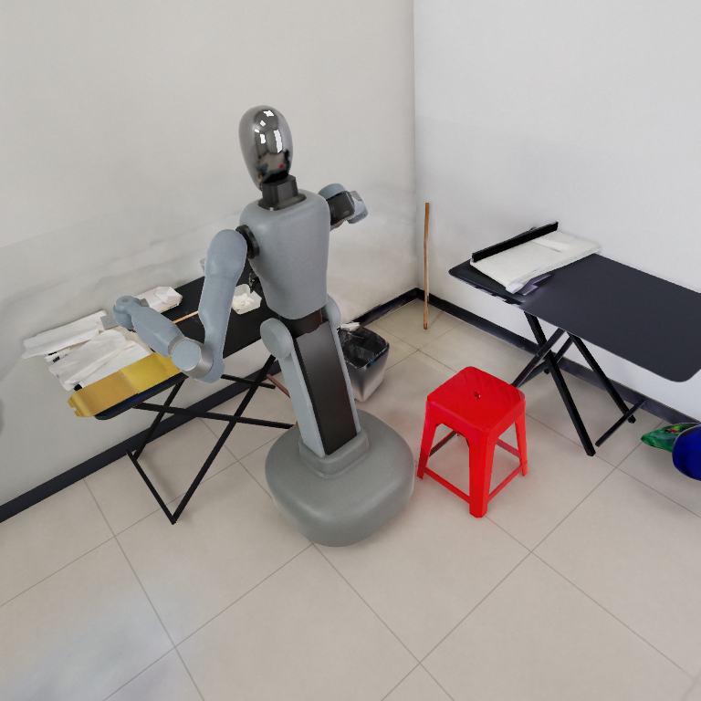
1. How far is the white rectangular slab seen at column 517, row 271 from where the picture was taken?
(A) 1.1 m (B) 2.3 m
B
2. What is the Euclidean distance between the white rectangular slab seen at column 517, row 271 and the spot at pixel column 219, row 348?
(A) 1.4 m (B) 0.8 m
A
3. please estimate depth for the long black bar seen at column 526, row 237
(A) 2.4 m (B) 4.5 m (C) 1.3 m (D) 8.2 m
A
